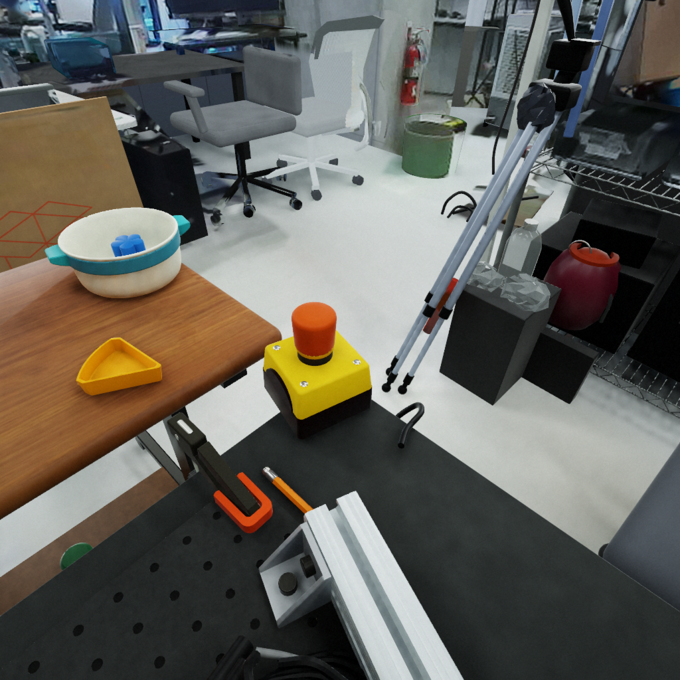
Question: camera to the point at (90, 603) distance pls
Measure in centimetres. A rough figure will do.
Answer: 28 cm

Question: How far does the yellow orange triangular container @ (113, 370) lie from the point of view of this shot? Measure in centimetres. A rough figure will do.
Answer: 43 cm

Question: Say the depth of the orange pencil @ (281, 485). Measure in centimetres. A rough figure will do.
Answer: 35 cm

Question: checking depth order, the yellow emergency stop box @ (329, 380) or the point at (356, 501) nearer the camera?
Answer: The point at (356, 501)

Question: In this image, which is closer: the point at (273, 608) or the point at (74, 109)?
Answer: The point at (273, 608)

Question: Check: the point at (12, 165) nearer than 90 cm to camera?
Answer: Yes

